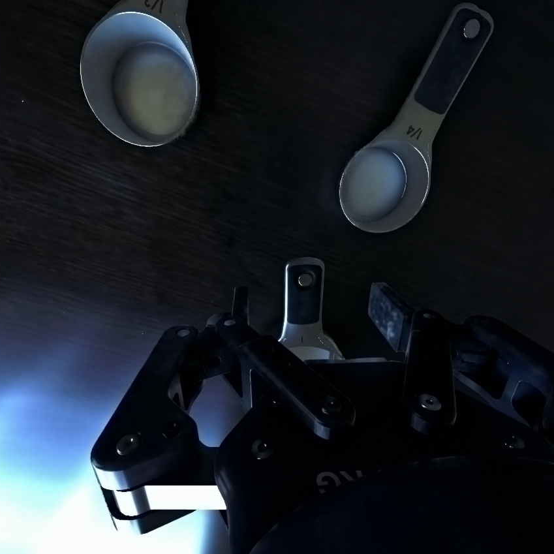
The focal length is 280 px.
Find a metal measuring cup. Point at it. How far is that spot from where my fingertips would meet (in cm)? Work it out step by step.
Where the fingertips would meet: pixel (307, 294), depth ~ 17.2 cm
Metal measuring cup: pixel (160, 104), depth ~ 18.5 cm
Forward = object depth - fingertip depth = 18.5 - 17.2 = 1.3 cm
Right of the fingertips ~ -9.3 cm
Down from the fingertips ~ -12.3 cm
Straight-line distance = sqrt(forward**2 + right**2 + down**2) = sqrt(1.3**2 + (-9.3)**2 + (-12.3)**2) = 15.5 cm
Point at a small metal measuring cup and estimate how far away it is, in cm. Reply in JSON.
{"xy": [382, 185], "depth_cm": 20.7}
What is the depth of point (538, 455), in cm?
6.5
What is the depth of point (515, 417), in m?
0.098
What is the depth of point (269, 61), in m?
0.179
